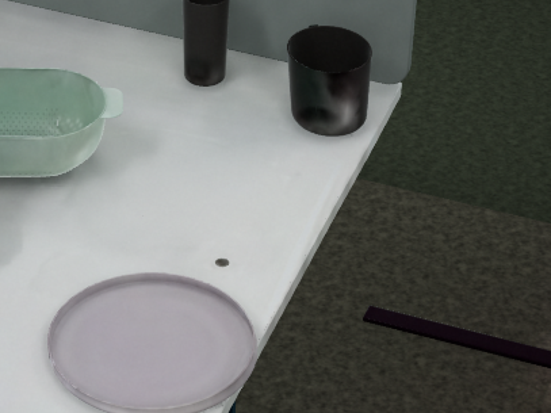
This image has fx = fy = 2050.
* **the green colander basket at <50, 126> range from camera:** 10 feet
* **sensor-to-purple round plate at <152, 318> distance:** 9 feet
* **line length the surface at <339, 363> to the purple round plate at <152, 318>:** 4 feet
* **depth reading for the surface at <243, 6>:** 10 feet
